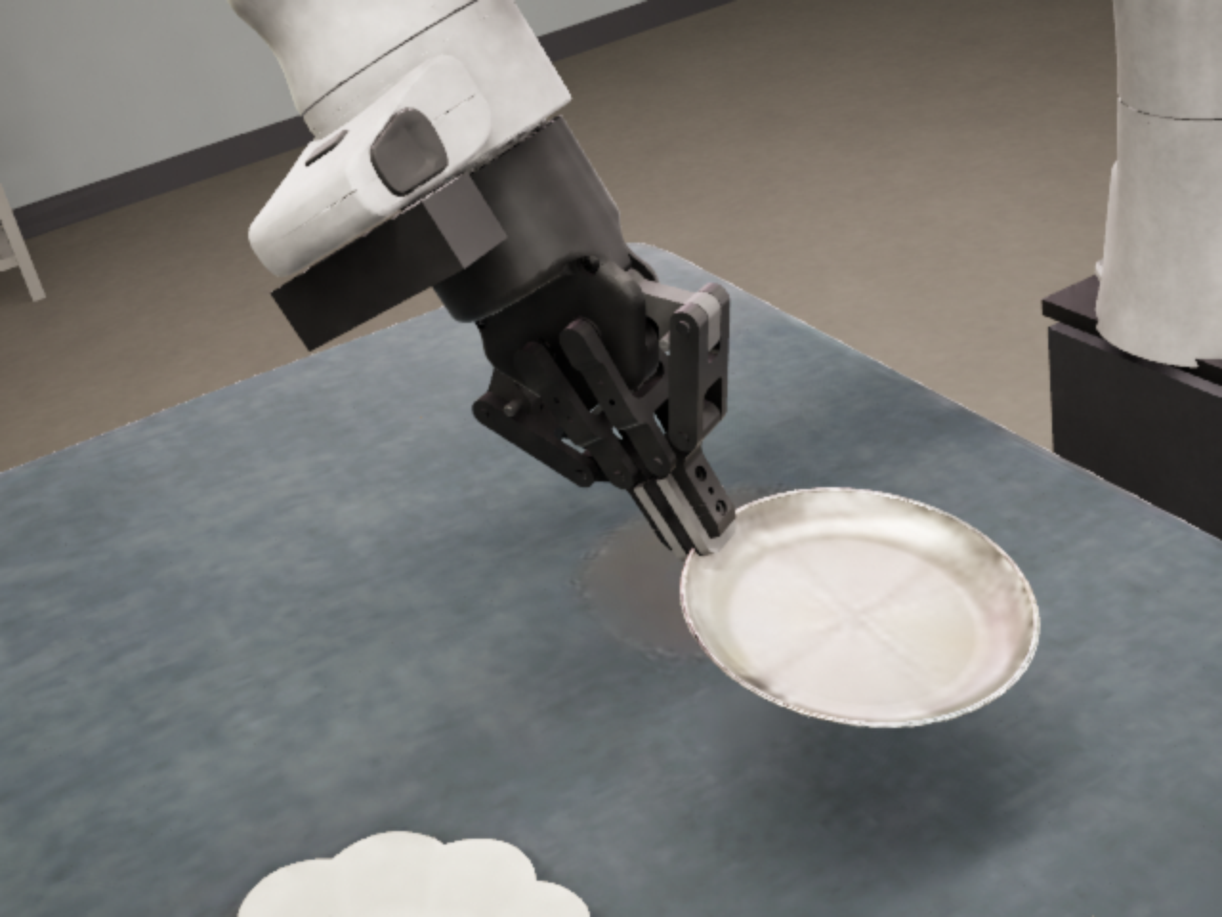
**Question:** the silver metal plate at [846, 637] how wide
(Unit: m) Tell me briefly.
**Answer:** Around 0.135 meters, I'd say.

